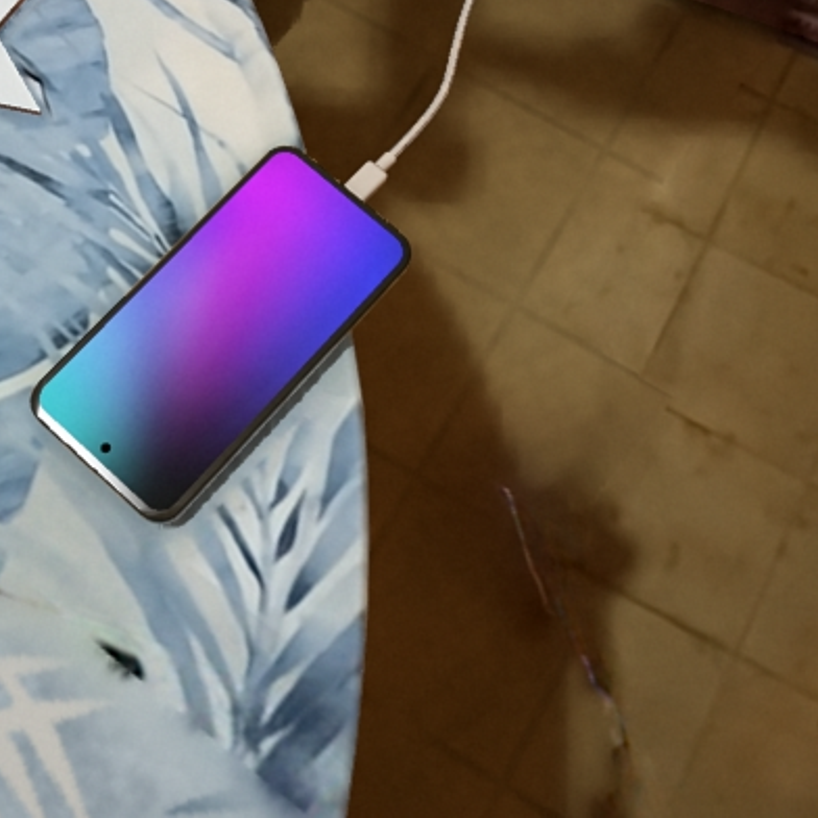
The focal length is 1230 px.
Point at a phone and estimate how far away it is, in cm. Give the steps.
Location: (282, 249)
Opposite edges: (91, 469), (348, 190)
Apparent size = sqrt((348 - 91)^2 + (469 - 190)^2) = 379 px
Physical size: about 15.3 cm
Distance from the camera = focal length * physical size / apparent size = 1230 * 15.3 / 379 = 49.7 cm
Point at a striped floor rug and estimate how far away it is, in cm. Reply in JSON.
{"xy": [816, 1], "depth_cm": 138.3}
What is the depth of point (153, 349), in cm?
48.3
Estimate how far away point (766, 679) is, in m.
1.18
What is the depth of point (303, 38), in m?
1.37
